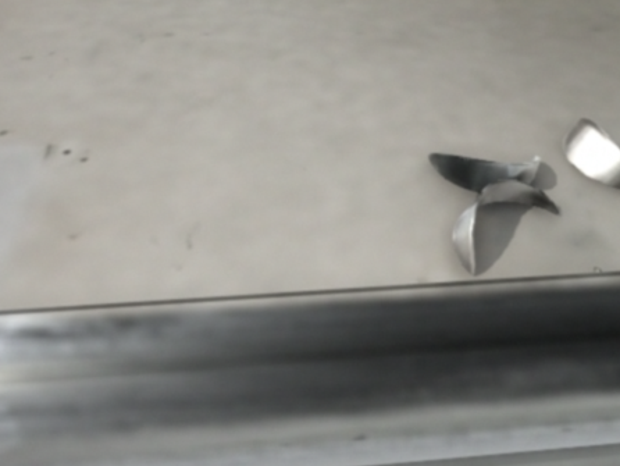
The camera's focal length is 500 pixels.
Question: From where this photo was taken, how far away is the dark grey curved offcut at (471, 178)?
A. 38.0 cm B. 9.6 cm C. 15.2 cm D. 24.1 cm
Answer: D. 24.1 cm

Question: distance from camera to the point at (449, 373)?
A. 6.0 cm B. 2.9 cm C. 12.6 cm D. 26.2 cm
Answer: C. 12.6 cm

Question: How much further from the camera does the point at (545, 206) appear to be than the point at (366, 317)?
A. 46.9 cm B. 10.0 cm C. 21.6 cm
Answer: B. 10.0 cm

